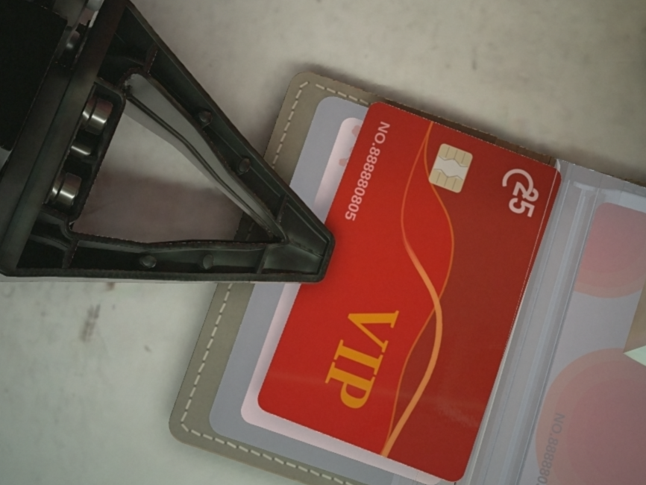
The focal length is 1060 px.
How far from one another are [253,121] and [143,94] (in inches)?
2.30

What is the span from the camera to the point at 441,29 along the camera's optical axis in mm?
305

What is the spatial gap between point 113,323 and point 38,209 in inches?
2.86

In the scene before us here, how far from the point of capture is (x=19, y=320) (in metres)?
0.291

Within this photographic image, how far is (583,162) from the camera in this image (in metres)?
0.294

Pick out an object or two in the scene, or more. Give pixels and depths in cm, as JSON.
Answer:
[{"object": "red card", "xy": [468, 248], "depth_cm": 27.2}]

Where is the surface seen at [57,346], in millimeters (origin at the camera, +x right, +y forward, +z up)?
(-72, 289, -28)

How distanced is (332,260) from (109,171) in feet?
0.242

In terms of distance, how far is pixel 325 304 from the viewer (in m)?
0.266

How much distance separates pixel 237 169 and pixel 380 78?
6.7cm

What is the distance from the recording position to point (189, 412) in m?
0.269

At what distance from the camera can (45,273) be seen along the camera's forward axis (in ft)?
0.736

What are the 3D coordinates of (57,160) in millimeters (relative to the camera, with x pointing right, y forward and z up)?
(-56, 225, 17)

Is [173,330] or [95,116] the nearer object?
[95,116]

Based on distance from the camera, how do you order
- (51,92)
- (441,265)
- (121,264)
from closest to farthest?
(51,92) < (121,264) < (441,265)

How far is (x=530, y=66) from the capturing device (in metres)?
0.301

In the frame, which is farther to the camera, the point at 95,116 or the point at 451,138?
the point at 451,138

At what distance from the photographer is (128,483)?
0.280 meters
